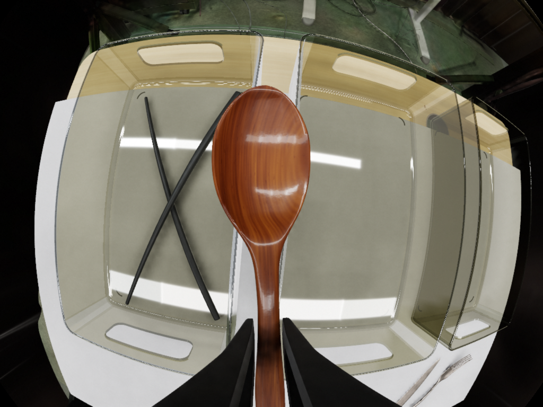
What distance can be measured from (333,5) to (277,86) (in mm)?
1216

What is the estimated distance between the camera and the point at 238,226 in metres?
0.089

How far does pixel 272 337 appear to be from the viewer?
9.0 centimetres

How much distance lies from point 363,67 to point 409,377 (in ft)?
1.427

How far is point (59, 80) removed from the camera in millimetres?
670

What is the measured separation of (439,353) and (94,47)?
1502mm

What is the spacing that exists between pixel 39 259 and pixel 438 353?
23.35 inches

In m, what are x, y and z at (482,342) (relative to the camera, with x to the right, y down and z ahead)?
(0.392, 0.258, 0.222)

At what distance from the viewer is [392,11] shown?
2.930 feet

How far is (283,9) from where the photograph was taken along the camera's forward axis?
33.77 inches

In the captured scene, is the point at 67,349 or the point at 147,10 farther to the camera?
the point at 147,10

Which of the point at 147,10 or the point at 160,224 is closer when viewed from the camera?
the point at 160,224

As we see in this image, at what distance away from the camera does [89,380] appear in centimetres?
18.3

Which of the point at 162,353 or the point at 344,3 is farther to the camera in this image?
the point at 344,3

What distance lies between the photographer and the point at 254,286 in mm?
203

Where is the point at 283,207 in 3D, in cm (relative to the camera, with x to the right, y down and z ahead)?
(0.5, 0.2, 9.8)

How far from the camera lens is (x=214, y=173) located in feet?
0.282
